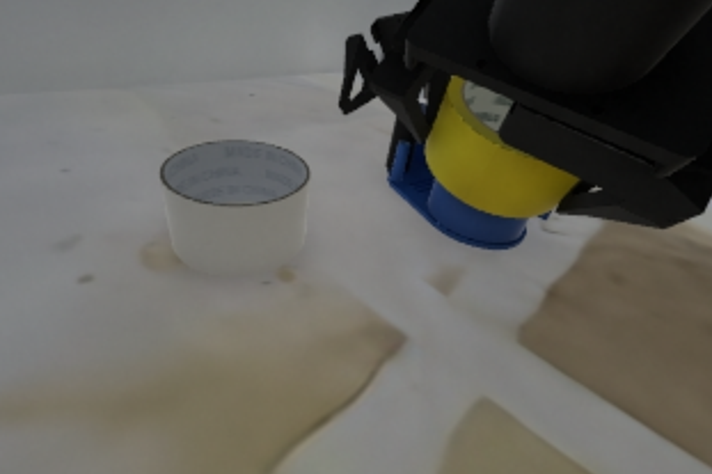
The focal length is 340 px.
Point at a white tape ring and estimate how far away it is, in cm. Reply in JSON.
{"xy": [218, 241], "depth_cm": 17.2}
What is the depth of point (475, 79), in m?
0.12
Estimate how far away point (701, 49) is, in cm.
11.5
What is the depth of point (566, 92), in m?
0.11
